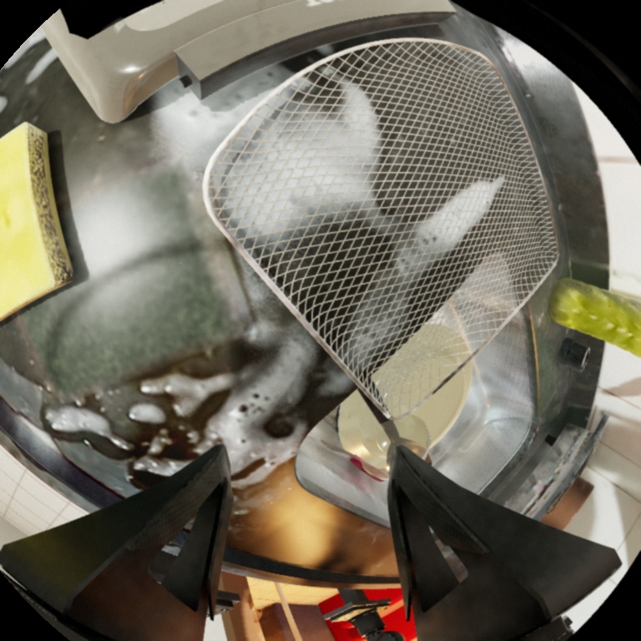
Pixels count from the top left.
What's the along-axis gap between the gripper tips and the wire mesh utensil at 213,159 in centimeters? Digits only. 4.3
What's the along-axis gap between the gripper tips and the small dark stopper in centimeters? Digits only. 18.1
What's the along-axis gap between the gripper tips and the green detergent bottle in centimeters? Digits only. 10.0
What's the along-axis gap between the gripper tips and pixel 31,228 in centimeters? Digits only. 1.1
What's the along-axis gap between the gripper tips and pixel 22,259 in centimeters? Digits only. 0.8
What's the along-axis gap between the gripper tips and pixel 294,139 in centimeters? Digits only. 7.1
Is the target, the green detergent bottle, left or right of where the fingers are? right
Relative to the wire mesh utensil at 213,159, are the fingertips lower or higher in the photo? lower
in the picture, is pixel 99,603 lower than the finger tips yes
